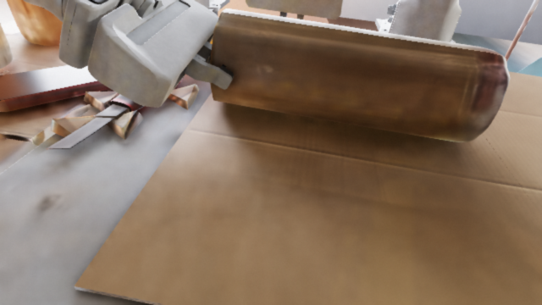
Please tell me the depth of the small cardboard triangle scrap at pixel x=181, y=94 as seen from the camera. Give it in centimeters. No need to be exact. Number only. 42
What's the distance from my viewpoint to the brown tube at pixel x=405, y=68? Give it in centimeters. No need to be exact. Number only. 33
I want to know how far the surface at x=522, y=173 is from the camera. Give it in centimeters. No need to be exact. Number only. 36
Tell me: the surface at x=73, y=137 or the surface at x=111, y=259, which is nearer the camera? surface at x=111, y=259
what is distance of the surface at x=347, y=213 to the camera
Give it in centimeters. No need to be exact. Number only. 28
